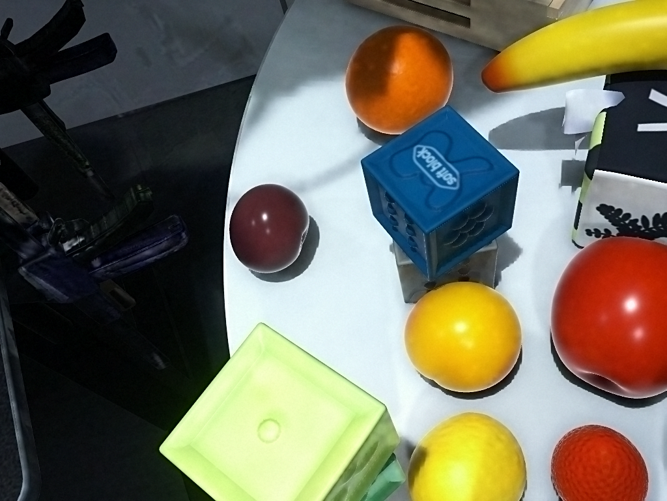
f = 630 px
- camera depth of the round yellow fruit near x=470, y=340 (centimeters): 31.5
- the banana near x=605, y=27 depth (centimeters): 31.9
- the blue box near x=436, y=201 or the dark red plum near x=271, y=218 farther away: dark red plum
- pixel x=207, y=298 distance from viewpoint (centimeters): 126.7
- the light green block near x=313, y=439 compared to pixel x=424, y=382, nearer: light green block near x=313, y=439
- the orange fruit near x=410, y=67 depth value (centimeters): 39.0
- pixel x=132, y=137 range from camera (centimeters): 151.0
